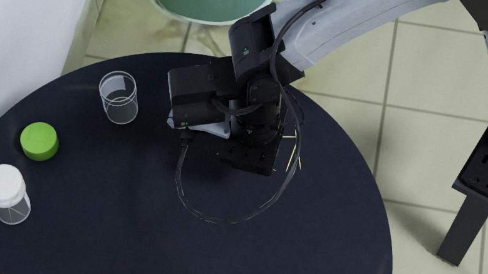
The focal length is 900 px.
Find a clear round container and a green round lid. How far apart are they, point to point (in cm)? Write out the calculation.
Clear round container: at (113, 92), depth ≈ 125.8 cm
Green round lid: at (41, 136), depth ≈ 122.0 cm
Offset in the image plane ≈ 11.3 cm
Depth offset = 125.8 − 122.0 = 3.8 cm
Straight-line distance = √(offset in the image plane² + depth offset²) = √(11.3² + 3.8²) = 11.9 cm
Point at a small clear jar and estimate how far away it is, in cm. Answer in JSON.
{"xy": [17, 209], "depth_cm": 115.5}
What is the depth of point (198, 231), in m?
1.18
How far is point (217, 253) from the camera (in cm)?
116.3
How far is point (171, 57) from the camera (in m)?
1.30
